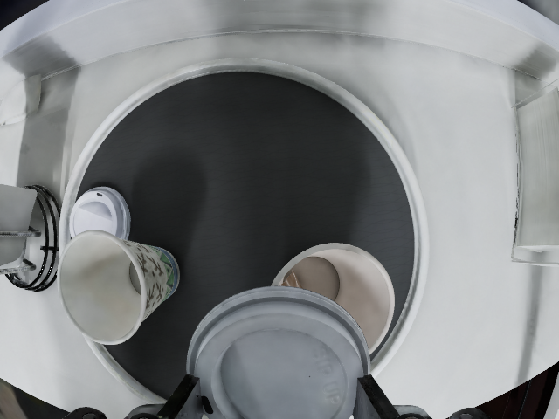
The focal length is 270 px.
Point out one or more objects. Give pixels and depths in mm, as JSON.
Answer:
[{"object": "clear napkin holder", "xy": [531, 108], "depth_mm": 277}, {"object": "white paper sheet", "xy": [22, 107], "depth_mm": 316}, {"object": "coffee cup", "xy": [113, 312], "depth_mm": 209}, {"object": "wire rack", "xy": [37, 188], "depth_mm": 288}]

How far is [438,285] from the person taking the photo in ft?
0.98

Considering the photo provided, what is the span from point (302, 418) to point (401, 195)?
25.5cm

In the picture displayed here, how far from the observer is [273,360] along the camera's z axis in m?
0.10

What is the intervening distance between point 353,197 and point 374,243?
0.06 metres

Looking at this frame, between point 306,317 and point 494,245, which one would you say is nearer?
point 306,317

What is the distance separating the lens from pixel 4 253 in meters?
0.20

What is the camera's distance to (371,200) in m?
0.29

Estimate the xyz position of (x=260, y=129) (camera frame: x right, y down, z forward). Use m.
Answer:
(-0.021, -0.089, 0.296)

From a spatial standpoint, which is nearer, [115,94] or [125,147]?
[125,147]

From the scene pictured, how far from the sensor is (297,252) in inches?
11.12

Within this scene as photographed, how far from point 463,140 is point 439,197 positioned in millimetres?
99

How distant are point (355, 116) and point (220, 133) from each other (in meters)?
0.16

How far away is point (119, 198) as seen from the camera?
28.0 centimetres

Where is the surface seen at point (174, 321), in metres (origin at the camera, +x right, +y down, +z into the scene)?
(-0.118, 0.126, 0.273)

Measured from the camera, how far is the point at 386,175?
292 millimetres

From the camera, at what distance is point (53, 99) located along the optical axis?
12.72 inches
